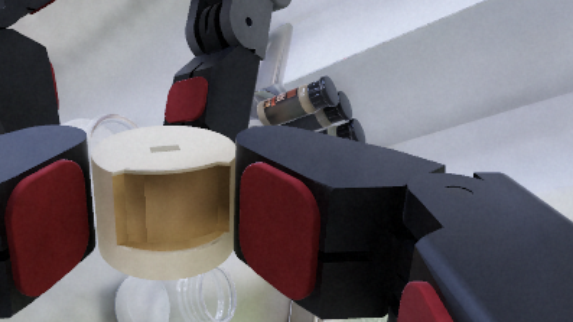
Prompt: Need depth of the beige cap at [134, 172] from the camera. I need it in inches.
Response: 5.6

Prompt: From where this photo was taken, how far away is the black lid spice jar at [283, 113] in inches?
Response: 26.6

Prompt: Tell me how far into the scene point [147, 62] sits, measured from the camera. I need it in inches.
Response: 21.3

Prompt: If I'm looking through this camera, how far away is point [210, 197] in inches?
Response: 6.1

Prompt: Taking point [181, 80] as the closer one, how much farther is point [85, 275] in inches?
Response: 3.3

Prompt: Report the depth value at point [513, 312]. I need it in inches.
Response: 3.3

Prompt: Report the depth value at point [145, 244]. I need it in inches.
Response: 5.9

Prompt: Range to point [123, 195] in inches?
Response: 5.7

